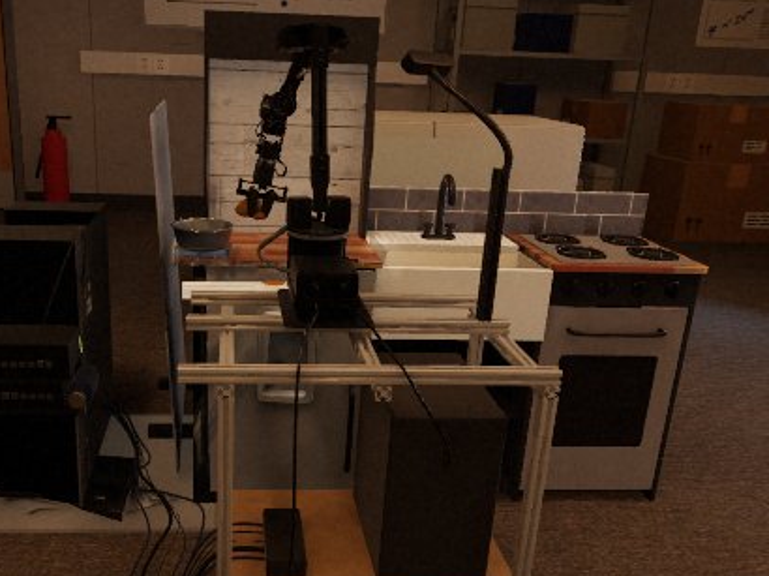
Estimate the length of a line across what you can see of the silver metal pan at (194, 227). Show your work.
Real size ≈ 10.5 cm
Edge pixels: (174, 232), (232, 232)
Apparent size = 232 - 174 = 58 px
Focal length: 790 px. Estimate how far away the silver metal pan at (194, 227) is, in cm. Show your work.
Depth = focal length × real size / apparent size = 790 × 10.5 / 58 = 143.0 cm
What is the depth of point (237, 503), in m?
1.332
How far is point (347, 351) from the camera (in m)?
1.530
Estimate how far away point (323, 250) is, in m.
1.220
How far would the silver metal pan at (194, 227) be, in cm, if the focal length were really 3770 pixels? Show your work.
Depth = focal length × real size / apparent size = 3770 × 10.5 / 58 = 682.5 cm
